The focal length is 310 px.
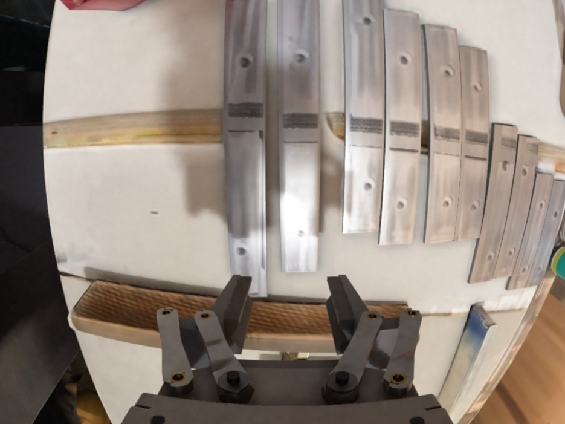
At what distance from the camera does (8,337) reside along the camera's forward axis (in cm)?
25.0

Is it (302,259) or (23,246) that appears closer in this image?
(302,259)

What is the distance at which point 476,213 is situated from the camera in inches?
10.28

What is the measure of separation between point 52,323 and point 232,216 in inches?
13.35

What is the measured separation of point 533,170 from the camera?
0.247 metres

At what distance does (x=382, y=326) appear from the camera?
129 mm

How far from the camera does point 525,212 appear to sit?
26.2cm

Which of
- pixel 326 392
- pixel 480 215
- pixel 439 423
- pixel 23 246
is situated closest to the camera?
pixel 439 423

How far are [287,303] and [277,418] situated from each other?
215 millimetres

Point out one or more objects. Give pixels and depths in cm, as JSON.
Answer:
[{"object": "loose metal bar", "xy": [248, 21], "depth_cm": 20.8}]

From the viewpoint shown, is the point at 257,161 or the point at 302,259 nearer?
the point at 257,161

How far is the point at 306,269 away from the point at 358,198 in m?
0.079

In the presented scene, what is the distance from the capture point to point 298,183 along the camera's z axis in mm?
250

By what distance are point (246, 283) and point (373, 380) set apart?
10.6 centimetres

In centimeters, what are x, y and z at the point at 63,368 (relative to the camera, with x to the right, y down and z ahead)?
(-34.1, 24.0, 35.4)

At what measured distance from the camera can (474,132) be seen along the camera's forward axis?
0.775ft

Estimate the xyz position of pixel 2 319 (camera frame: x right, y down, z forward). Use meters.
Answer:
(-0.363, 0.139, 0.268)

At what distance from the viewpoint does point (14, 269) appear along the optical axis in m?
0.371
